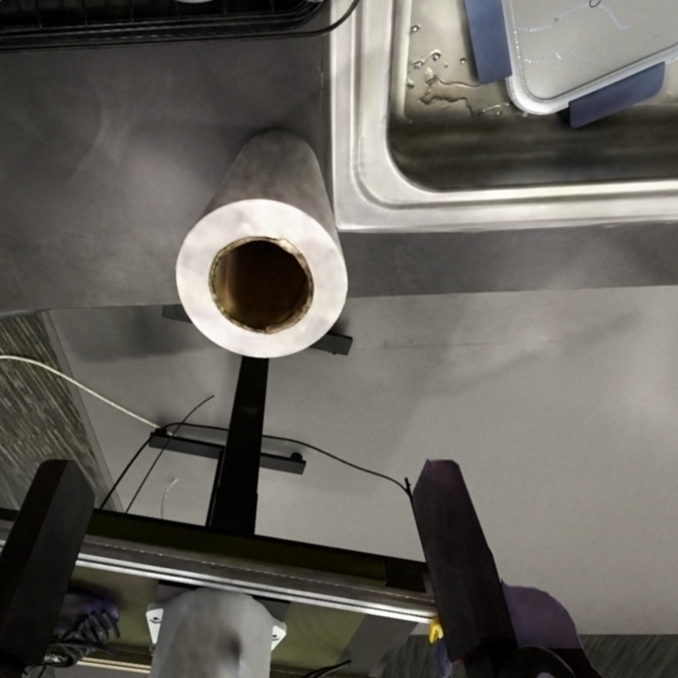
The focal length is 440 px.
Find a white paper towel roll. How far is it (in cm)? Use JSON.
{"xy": [242, 290], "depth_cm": 19.6}
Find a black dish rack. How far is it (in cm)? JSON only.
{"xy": [183, 23], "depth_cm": 22.6}
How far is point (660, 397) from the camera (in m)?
1.518
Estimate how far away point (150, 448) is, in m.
1.713
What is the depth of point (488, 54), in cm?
39.4
